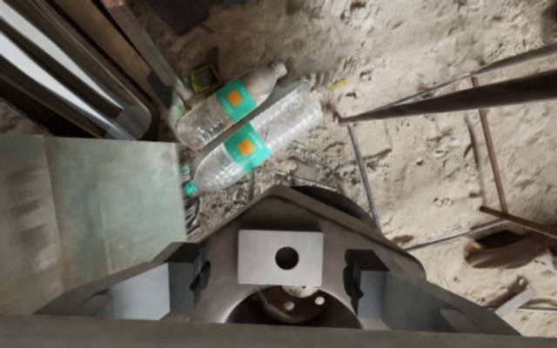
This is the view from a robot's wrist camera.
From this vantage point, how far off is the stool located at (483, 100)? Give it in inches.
Roughly 5.0 in from the viewpoint.
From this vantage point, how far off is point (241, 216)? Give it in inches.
Roughly 3.9 in from the viewpoint.
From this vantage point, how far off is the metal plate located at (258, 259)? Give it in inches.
Roughly 3.7 in from the viewpoint.
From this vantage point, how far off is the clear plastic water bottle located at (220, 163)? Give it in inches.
Roughly 14.9 in from the viewpoint.
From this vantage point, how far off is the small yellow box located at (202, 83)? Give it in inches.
Roughly 16.5 in from the viewpoint.
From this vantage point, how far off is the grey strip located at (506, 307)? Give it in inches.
Roughly 19.6 in from the viewpoint.
